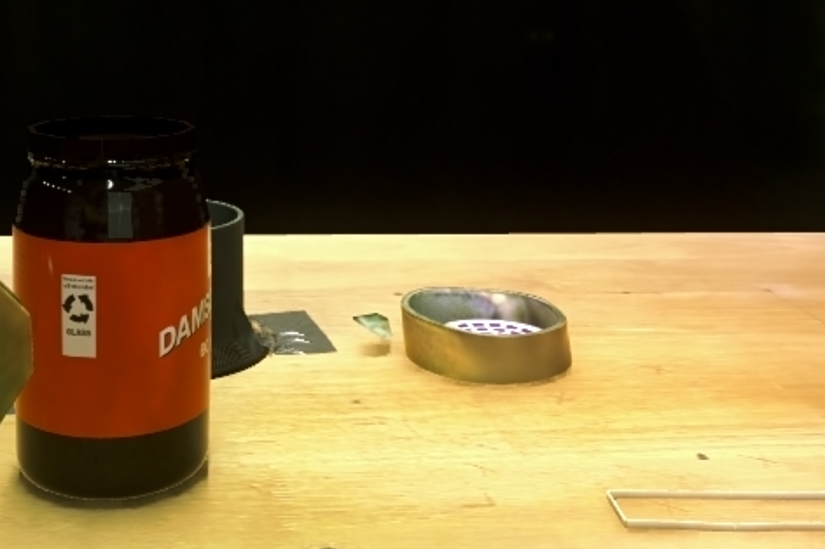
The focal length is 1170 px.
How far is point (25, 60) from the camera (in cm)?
102.1
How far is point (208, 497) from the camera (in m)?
0.419
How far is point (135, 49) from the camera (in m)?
1.013
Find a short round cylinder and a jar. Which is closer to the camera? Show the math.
Short round cylinder: pixel (535, 348), depth ~ 53.5 cm
Jar: pixel (103, 270), depth ~ 39.6 cm
Comparison: 39.6 < 53.5
Closer: jar
